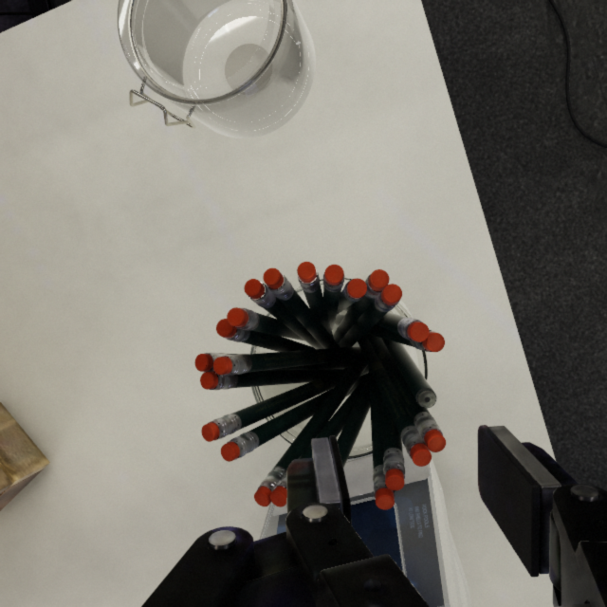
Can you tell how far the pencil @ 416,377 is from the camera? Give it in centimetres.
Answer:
22.6 cm.
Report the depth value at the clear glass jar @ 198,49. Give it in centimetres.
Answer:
39.2 cm.
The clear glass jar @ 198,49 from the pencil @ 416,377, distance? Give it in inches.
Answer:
11.3 in.
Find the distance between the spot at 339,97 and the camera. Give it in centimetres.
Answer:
38.1 cm.
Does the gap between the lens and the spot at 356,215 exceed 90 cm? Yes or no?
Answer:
No.
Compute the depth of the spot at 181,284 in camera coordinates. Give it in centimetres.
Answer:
41.2 cm.
